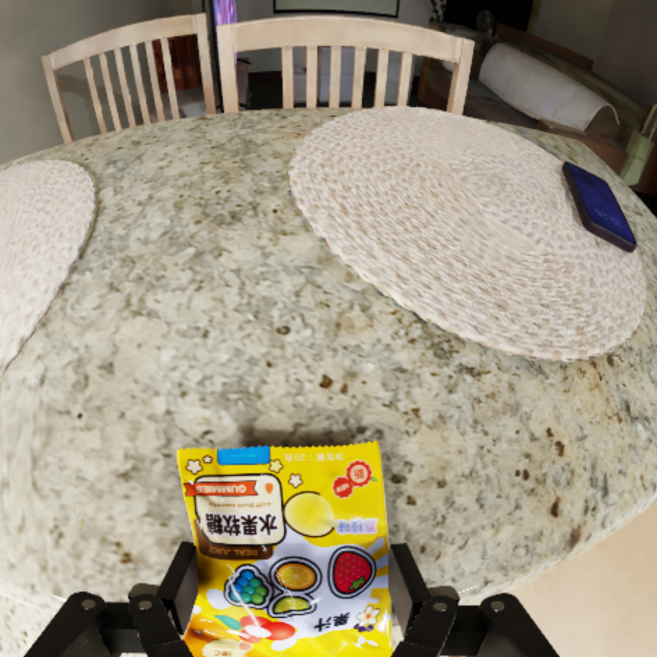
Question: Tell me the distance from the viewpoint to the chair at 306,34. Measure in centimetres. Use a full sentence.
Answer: The estimated depth of the chair at 306,34 from the camera is 45.7 cm.

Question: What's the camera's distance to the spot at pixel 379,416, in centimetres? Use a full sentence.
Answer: The spot at pixel 379,416 has a depth from the camera of 17.3 cm.

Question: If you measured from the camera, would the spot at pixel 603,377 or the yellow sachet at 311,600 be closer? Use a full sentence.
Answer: Between the spot at pixel 603,377 and the yellow sachet at 311,600, the one more in the foreground is the yellow sachet at 311,600.

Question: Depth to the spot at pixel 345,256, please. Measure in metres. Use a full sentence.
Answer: The distance between the lens and the spot at pixel 345,256 is 0.225 m.

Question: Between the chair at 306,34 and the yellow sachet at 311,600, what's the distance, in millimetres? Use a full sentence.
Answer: The chair at 306,34 and the yellow sachet at 311,600 sit about 706 mm from each other.

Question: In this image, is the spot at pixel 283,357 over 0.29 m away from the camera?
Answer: no

